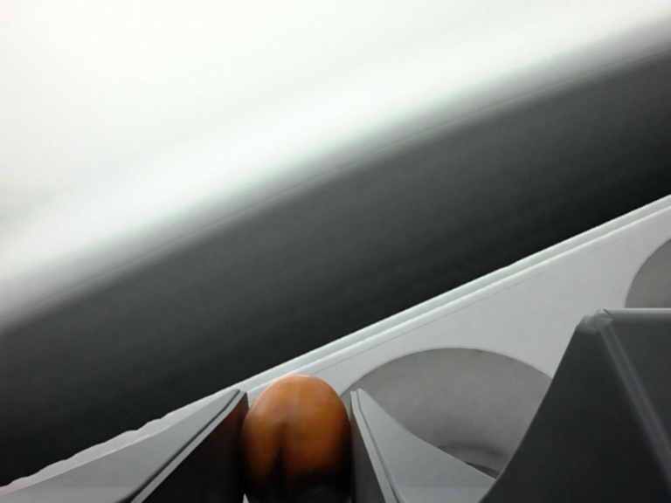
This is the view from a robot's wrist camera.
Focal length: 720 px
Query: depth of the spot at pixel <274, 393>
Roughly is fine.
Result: Roughly 12 cm.
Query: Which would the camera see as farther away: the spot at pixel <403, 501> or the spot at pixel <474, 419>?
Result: The spot at pixel <474, 419> is the more distant one.
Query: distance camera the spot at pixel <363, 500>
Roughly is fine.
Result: It's roughly 9 cm from the lens.
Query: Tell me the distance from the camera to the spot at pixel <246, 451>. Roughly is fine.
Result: 12 cm, roughly.
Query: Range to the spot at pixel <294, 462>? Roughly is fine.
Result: Estimated at 11 cm.
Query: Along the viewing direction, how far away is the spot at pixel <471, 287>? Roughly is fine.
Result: 27 cm.
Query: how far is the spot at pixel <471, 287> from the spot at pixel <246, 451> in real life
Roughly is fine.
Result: Close to 17 cm.
